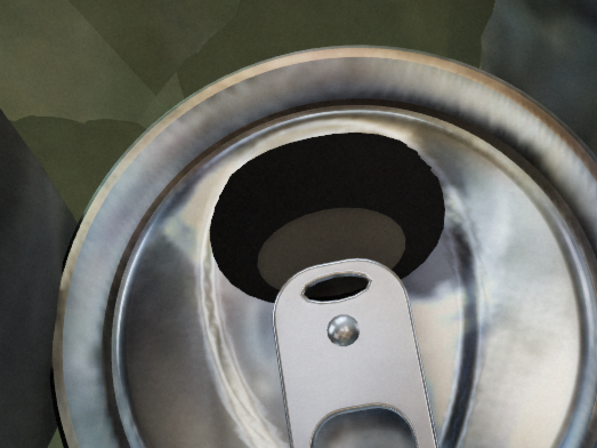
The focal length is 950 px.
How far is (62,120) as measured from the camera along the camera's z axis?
0.571ft

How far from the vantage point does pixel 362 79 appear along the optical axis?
3.67 inches

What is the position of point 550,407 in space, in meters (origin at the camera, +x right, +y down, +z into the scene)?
(0.021, 0.015, 0.080)

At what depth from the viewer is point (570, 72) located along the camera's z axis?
13.3 centimetres

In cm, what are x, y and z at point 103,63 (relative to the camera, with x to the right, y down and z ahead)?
(-3.7, -3.0, 17.8)

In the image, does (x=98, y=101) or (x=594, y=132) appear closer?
(x=594, y=132)

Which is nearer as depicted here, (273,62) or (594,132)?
(273,62)

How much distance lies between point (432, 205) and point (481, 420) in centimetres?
2.0

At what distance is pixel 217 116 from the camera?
9.4 cm

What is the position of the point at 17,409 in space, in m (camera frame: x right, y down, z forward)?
(-0.023, 0.015, 0.077)

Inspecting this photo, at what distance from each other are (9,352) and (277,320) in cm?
2.4

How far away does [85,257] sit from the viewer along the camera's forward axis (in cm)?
8.9

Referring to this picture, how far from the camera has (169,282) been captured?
0.089 meters

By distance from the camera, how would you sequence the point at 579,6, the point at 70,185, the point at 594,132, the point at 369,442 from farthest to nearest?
the point at 70,185
the point at 594,132
the point at 579,6
the point at 369,442

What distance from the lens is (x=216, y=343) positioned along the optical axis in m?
0.087

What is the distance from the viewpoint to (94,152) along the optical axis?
184mm

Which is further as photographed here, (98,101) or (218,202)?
(98,101)

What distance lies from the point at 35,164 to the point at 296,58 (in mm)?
27

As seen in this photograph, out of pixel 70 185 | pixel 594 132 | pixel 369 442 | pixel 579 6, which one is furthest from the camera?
pixel 70 185

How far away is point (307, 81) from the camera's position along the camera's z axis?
0.094 meters
